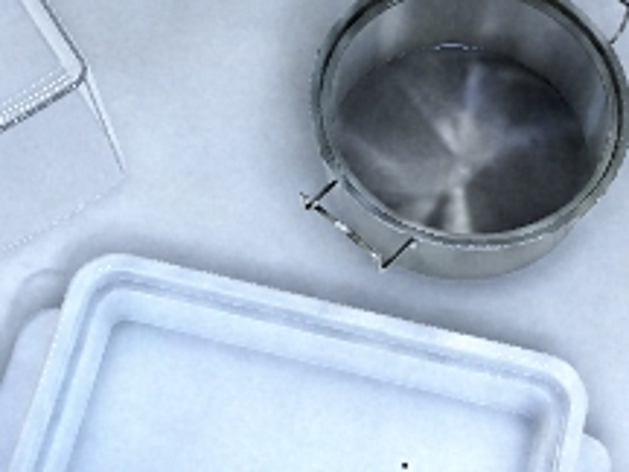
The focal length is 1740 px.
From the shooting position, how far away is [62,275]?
21.63 inches

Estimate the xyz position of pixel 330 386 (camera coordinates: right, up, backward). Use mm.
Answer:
(5, -46, -533)

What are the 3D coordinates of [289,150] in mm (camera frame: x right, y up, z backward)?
(-8, 28, -571)

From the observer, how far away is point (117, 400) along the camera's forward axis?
529 millimetres

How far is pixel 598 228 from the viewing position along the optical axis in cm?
56.2

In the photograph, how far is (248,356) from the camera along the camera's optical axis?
53.7 cm

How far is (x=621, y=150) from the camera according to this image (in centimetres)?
53.2

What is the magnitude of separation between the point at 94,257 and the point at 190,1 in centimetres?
10.0

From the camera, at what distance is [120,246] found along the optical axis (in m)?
0.554

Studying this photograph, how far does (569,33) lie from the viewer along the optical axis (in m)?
0.556

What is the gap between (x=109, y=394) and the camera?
530 millimetres
